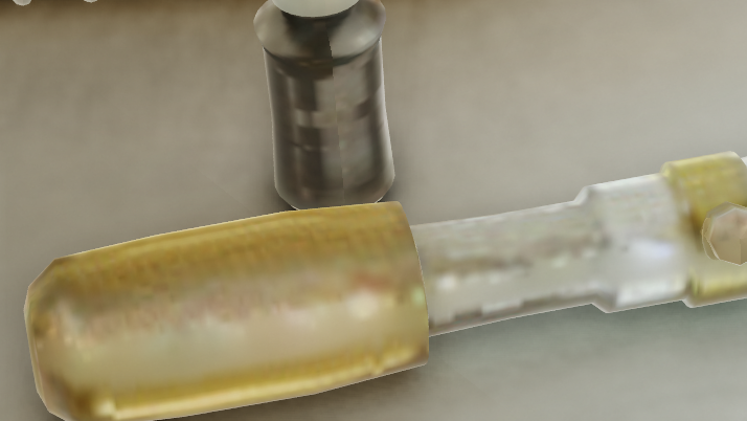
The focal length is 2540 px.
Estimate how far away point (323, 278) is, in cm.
38.8
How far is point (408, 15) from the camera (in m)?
0.495
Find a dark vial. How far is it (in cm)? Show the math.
Position in the image: (317, 167)
Endpoints: (265, 74), (382, 63)
Span in pixels = √((382 - 265)² + (74 - 63)²) = 118 px
Real span ≈ 2.0 cm
Depth = focal length · real span / span in pixels = 2540 · 2.0 / 118 = 43.1 cm
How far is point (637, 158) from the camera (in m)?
0.454
